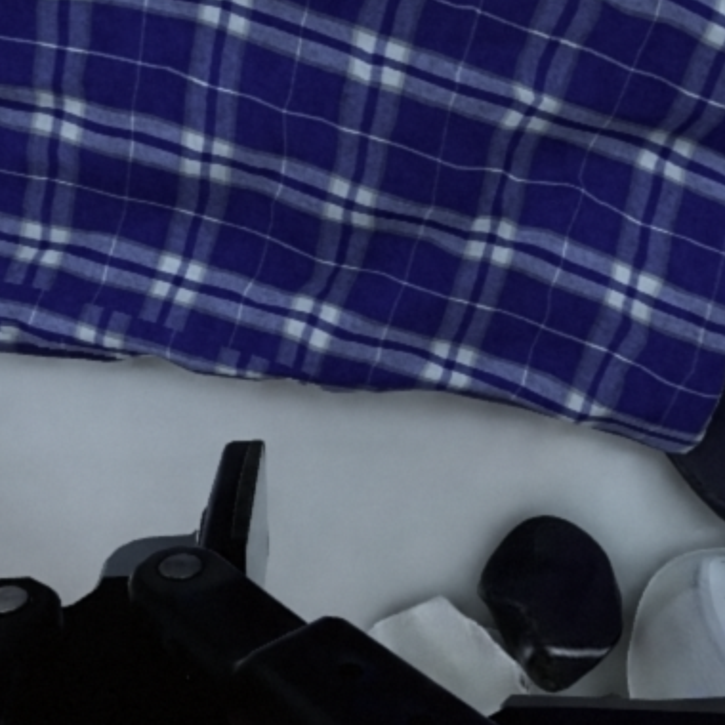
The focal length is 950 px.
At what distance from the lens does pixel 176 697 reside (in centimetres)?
10.9

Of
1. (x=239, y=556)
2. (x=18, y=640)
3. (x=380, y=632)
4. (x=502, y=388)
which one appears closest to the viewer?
(x=18, y=640)

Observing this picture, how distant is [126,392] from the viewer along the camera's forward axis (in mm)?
503

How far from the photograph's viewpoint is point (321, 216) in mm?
446

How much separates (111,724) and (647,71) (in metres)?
0.388

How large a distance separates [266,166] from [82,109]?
90 millimetres

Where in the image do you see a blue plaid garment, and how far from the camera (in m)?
[493,161], 0.443 m

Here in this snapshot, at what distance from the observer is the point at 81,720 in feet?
0.347

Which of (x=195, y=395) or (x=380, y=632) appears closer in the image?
(x=195, y=395)

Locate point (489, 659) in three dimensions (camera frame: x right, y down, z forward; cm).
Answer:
(6.6, 15.5, 51.4)

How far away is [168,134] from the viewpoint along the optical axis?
1.415ft

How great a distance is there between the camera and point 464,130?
1.405ft

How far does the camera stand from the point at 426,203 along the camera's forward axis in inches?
17.39

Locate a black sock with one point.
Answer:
(527, 577)

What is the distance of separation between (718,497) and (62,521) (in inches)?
13.71

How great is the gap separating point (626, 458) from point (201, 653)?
45.1 cm

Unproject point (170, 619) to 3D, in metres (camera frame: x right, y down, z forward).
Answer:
(-0.020, 0.027, 0.102)

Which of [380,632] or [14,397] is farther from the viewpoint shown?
[380,632]

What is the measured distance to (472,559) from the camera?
1.766 ft
